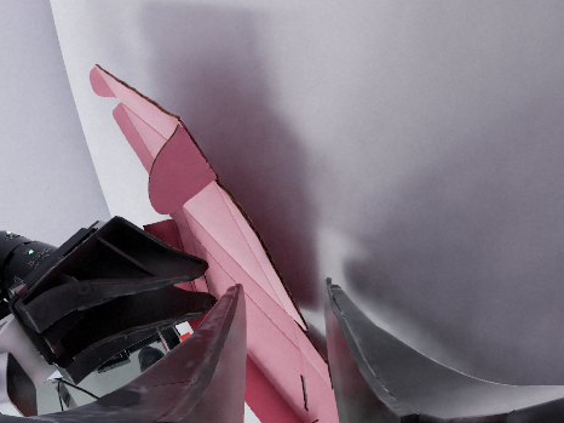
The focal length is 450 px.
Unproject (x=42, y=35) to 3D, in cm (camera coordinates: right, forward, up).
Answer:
(-46.1, 72.5, 33.0)

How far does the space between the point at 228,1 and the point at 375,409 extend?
5.05 inches

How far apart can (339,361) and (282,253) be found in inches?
3.01

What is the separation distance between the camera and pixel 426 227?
101mm

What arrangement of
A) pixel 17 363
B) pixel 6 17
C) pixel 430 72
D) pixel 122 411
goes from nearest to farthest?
pixel 122 411
pixel 430 72
pixel 17 363
pixel 6 17

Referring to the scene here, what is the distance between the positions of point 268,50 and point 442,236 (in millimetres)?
75

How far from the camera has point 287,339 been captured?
212 mm

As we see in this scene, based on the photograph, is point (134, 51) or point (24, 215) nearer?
point (134, 51)

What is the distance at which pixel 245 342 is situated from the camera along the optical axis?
0.442ft

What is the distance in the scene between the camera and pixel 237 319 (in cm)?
12.2

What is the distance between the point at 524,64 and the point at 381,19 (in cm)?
3.4

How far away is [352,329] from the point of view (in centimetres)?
10.0

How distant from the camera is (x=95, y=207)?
922 mm

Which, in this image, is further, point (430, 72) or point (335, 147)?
point (335, 147)

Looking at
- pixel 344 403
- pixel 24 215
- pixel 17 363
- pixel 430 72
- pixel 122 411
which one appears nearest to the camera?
pixel 122 411

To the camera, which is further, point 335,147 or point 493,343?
point 335,147

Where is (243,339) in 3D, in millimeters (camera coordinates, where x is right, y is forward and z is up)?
(-12, 133, -39)

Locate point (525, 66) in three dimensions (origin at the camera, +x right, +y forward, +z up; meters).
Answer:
(0.040, 0.063, 0.024)

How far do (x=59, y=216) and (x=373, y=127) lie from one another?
92.6cm

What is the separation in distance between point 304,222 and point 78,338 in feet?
0.74

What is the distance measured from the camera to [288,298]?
0.508 feet

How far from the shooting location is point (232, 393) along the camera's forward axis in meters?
0.10

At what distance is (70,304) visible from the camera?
0.839 feet
